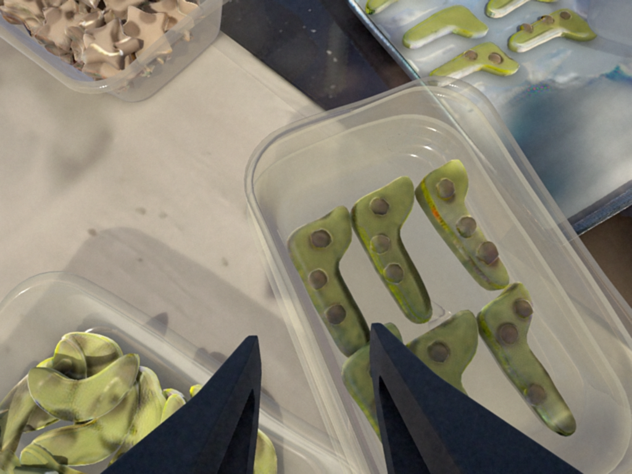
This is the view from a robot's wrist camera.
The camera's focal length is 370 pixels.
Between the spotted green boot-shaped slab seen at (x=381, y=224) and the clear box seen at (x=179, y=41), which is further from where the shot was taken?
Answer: clear box
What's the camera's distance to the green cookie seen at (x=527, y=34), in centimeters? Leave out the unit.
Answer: 29.5
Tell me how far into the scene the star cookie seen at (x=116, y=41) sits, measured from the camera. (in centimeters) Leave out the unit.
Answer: 23.3
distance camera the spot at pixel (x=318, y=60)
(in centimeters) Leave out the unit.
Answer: 29.3
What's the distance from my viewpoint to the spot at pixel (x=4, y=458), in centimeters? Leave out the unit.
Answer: 16.1
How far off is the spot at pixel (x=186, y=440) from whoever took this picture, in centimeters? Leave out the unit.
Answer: 6.1
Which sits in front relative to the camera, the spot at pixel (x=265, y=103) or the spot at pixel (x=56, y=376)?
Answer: spot at pixel (x=56, y=376)
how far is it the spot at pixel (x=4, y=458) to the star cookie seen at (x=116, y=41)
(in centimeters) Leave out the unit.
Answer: 23.2
